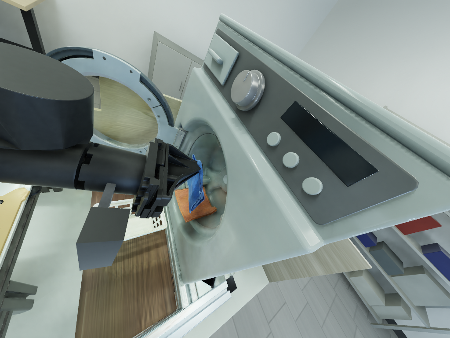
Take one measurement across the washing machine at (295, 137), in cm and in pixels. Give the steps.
Physical span ≈ 22.1 cm
Edges: (272, 42), (323, 245)
Span in the image = √((323 - 272)² + (245 - 42)²) = 209 px
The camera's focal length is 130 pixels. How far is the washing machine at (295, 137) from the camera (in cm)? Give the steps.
Depth = focal length · physical span / span in the image = 130 · 22.1 / 209 = 13.7 cm
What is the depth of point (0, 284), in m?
0.20
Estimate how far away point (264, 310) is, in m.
1.19
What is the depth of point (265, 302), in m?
1.23
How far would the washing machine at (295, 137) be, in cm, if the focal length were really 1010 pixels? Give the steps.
Depth = focal length · physical span / span in the image = 1010 · 22.1 / 209 = 106.8 cm
